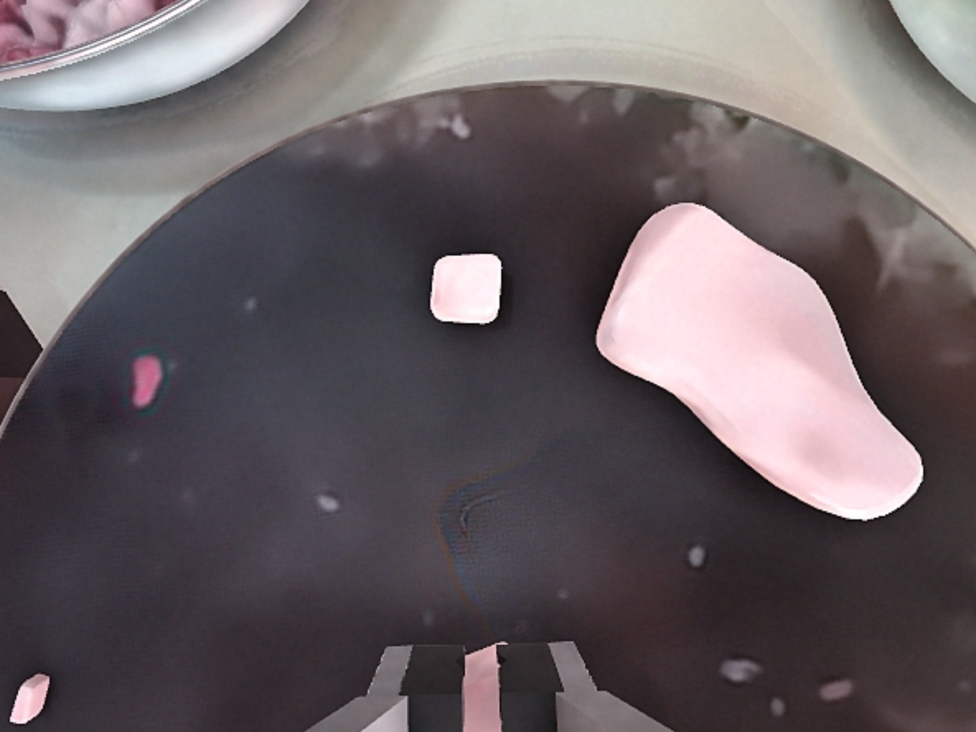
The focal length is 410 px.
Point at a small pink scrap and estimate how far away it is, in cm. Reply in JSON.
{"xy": [30, 693], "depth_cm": 9.8}
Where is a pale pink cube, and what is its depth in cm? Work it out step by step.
Pixel: (462, 299)
Opposite edges: (431, 288), (499, 288)
Size in the image = 499 - 431 = 68 px
True size ≈ 1.6 cm
Distance = focal length * true size / size in the image = 410 * 1.6 / 68 = 9.6 cm
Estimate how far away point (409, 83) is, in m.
0.15
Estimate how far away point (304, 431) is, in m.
0.11
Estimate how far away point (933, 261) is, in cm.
10.9
